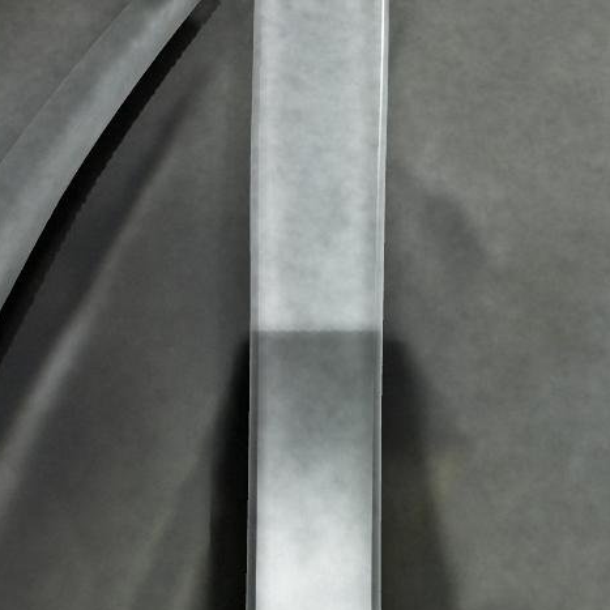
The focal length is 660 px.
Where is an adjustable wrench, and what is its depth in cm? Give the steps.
Location: (294, 197)
Edge pixels: (250, 312), (382, 314)
Span in the image = √((382 - 250)² + (314 - 312)²) = 132 px
Actual span ≈ 2.1 cm
Depth = focal length × actual span / span in the image = 660 × 2.1 / 132 = 10.5 cm
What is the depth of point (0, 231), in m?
0.105
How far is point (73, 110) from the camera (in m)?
0.113
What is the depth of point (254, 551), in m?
0.096
